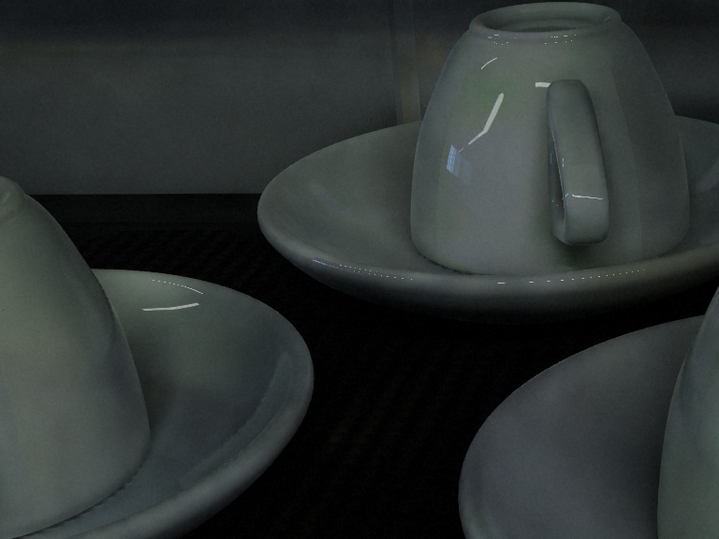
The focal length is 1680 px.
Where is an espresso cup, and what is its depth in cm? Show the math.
Position in the image: (599, 144)
Edges: (416, 146), (678, 128)
Apparent size = sqrt((678 - 416)^2 + (146 - 128)^2) = 263 px
Actual size ≈ 5.7 cm
Distance = focal length * actual size / apparent size = 1680 * 5.7 / 263 = 36.4 cm
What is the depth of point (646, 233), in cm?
35.8
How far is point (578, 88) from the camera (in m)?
0.347
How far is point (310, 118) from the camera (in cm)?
45.1
